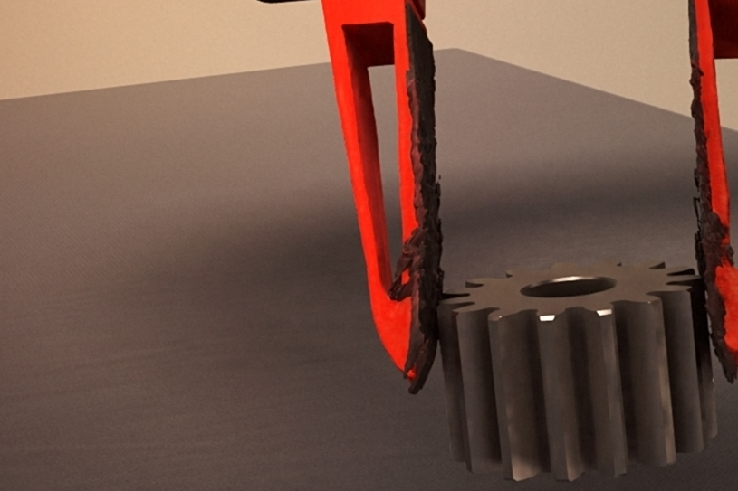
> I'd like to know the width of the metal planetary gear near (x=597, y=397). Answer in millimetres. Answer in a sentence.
The estimated width of the metal planetary gear near (x=597, y=397) is 42 millimetres.
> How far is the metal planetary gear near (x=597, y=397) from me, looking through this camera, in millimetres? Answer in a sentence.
From where the picture was taken, the metal planetary gear near (x=597, y=397) is about 367 millimetres away.
